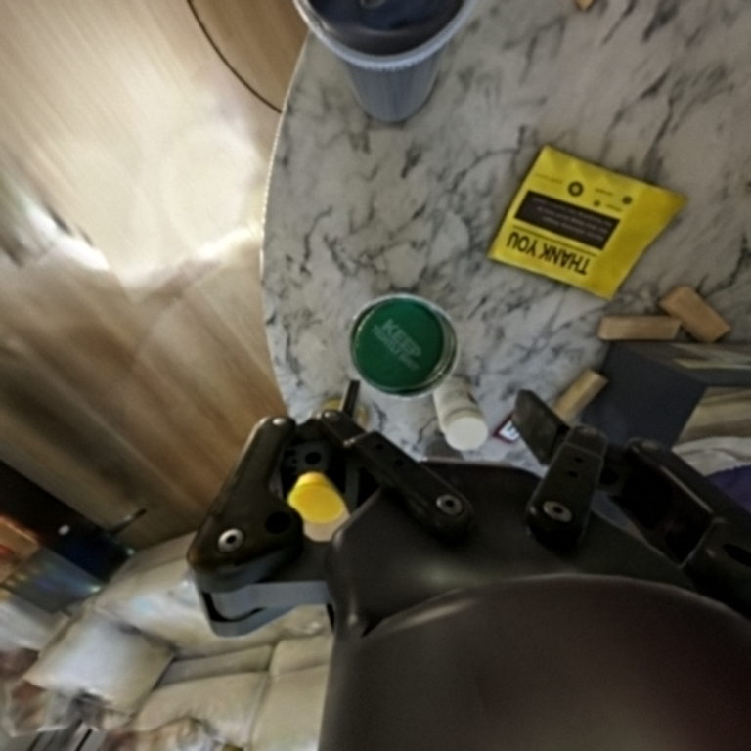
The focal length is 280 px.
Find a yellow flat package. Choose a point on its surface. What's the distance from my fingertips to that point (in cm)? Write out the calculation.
Where the fingertips would meet: at (434, 389), depth ~ 16.8 cm
Yellow flat package: at (577, 242), depth ~ 29.2 cm
Ahead = object depth - fingertip depth = 29.2 - 16.8 = 12.4 cm
Right of the fingertips ~ 17.3 cm
Down from the fingertips ~ -14.6 cm
Total distance = sqrt(ahead**2 + right**2 + down**2) = sqrt(12.4**2 + 17.3**2 + (-14.6)**2) = 25.8 cm
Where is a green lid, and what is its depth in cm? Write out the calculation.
Location: (401, 328)
Edges: (399, 299), (399, 390)
Size in pixels = 390 - 299 = 91 px
True size ~ 8.3 cm
Distance = focal length * true size / size in pixels = 280 * 8.3 / 91 = 25.5 cm
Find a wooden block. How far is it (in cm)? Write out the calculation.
Location: (703, 314)
Edges: (670, 292), (718, 337)
Size in pixels = sqrt((718 - 670)**2 + (337 - 292)**2) = 66 px
True size ~ 7.8 cm
Distance = focal length * true size / size in pixels = 280 * 7.8 / 66 = 33.1 cm
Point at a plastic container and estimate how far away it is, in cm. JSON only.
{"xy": [404, 76], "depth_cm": 19.0}
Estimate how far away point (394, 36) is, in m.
0.15
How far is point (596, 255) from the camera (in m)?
0.29
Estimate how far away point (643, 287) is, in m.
0.32
